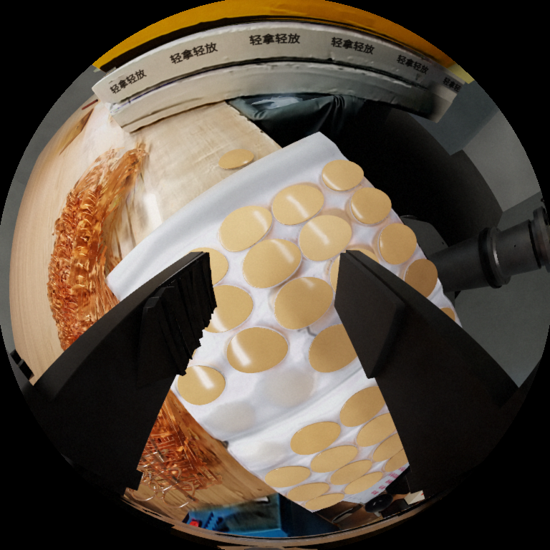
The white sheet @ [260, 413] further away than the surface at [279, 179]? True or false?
False.
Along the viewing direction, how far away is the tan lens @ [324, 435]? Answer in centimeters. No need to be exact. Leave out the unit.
13
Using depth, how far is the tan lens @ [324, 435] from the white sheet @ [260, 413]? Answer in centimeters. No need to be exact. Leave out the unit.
6
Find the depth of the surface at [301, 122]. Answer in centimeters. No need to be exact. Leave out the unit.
28
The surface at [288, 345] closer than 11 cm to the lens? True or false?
False.
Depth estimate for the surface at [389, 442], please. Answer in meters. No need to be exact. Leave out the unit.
0.12
